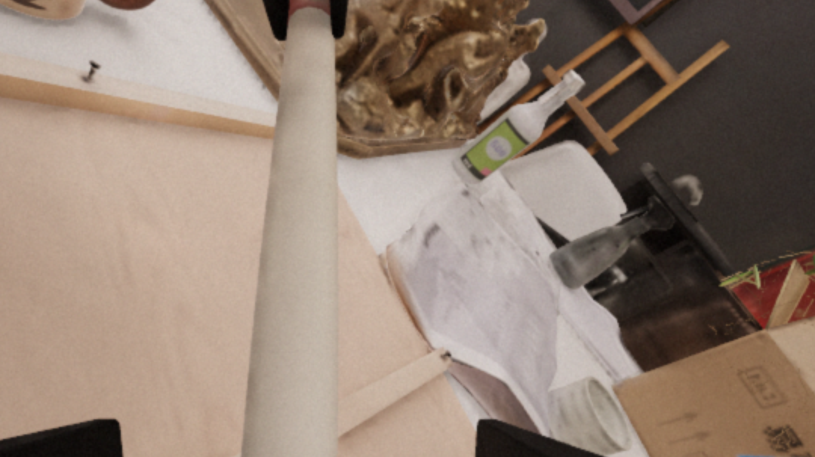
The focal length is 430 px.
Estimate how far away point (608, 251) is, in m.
0.762
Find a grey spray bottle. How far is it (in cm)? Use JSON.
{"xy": [572, 261], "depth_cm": 79.0}
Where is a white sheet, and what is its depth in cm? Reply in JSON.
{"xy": [605, 335], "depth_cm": 80.0}
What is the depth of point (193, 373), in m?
0.252
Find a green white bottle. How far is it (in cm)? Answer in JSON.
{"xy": [495, 153], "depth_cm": 71.3}
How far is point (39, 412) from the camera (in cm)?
19.6
